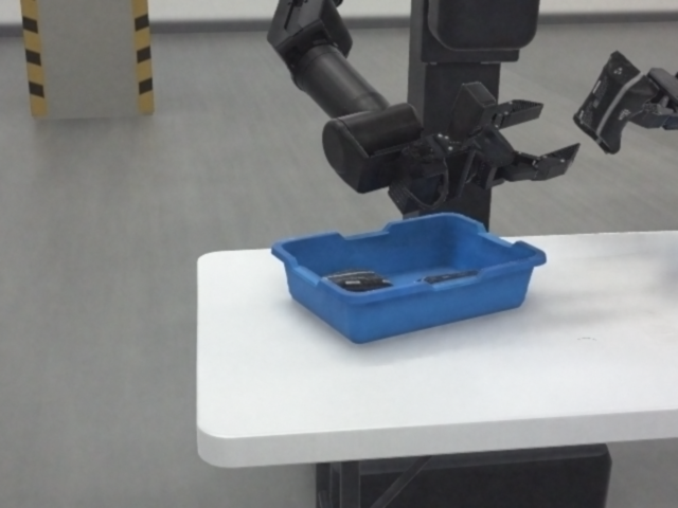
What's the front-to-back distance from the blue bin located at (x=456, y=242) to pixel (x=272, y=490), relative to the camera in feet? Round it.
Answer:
3
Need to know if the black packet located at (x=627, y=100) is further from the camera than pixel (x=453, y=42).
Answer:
No.
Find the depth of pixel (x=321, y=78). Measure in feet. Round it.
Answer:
5
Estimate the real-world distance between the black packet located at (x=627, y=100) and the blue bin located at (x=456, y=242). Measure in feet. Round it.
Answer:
1
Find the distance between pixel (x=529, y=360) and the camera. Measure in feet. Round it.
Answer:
4
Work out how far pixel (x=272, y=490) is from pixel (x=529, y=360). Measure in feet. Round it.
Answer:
4
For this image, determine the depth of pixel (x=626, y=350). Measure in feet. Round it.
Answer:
4
